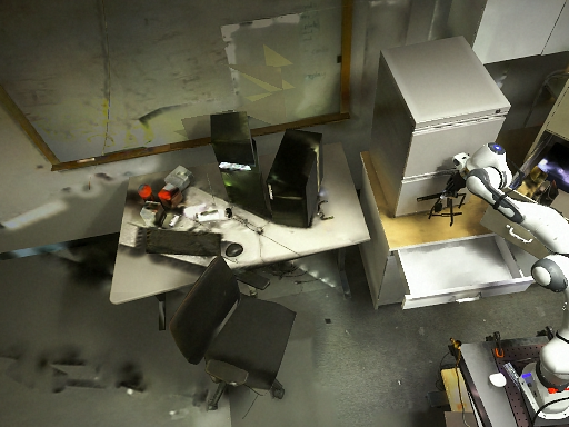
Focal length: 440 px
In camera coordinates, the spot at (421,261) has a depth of 2.25 m.
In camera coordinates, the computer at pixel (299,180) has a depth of 2.19 m.
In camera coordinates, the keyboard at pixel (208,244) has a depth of 2.43 m.
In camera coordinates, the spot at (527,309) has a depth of 2.83 m.
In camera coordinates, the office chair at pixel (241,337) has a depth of 2.41 m.
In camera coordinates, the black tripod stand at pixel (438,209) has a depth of 1.94 m.
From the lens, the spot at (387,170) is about 2.20 m away.
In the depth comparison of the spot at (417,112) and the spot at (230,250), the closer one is the spot at (417,112).
